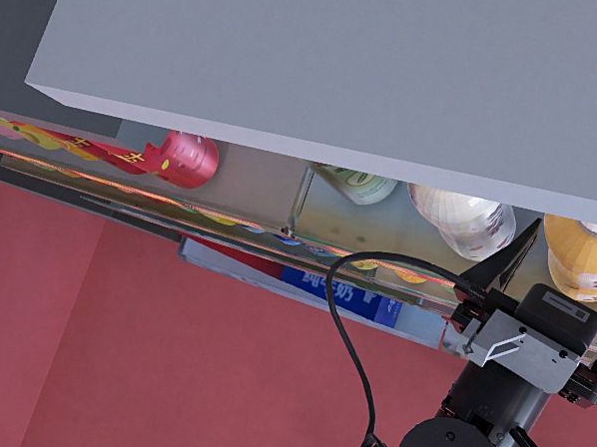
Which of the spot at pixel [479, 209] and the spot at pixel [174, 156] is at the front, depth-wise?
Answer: Looking at the spot at pixel [479, 209] and the spot at pixel [174, 156], the camera sits closer to the spot at pixel [479, 209].
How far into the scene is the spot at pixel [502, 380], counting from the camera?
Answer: The spot at pixel [502, 380] sits 40.4 cm from the camera.
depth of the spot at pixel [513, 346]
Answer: The spot at pixel [513, 346] sits 36.1 cm from the camera.
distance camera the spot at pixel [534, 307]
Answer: The depth at the spot at pixel [534, 307] is 34.6 cm.
